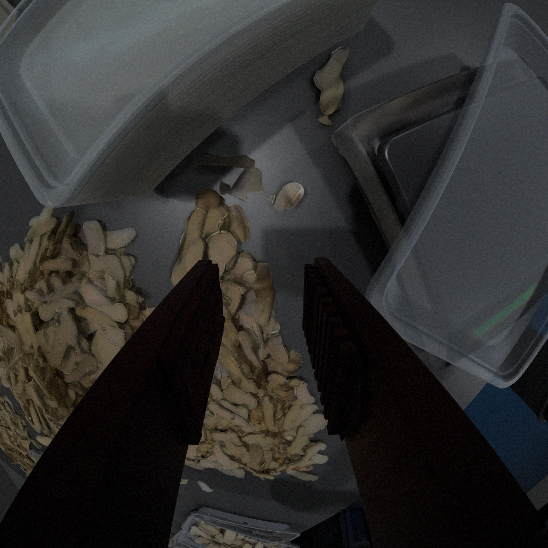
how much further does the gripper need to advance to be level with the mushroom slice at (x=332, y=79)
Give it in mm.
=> The mushroom slice at (x=332, y=79) is 151 mm ahead.
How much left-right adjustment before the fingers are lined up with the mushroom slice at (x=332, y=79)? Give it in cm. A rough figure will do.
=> Best guess: 6 cm right.
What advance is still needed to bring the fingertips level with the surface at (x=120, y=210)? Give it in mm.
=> It's 169 mm.
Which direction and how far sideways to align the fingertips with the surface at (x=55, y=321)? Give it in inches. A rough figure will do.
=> That's 9 in left.
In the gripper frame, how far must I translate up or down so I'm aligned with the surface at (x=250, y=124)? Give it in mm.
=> The gripper should go 80 mm up.
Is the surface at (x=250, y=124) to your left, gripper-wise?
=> Yep.
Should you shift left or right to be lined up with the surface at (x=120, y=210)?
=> I'd say left.
